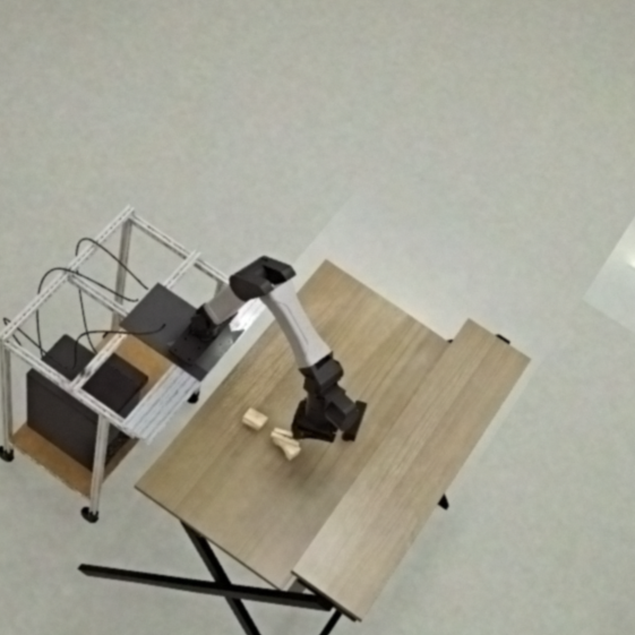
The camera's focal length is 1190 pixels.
From the viewpoint of this photo, the surface at (383, 534) is 2.58 metres away.
The depth of the surface at (384, 382) is 2.93 metres.
Measured from the camera, the surface at (367, 449) is 2.82 metres away.
The surface at (481, 377) lies at roughly 2.84 metres from the camera.
The segment joining the surface at (384, 382) and the surface at (481, 377) has a length of 0.24 metres.
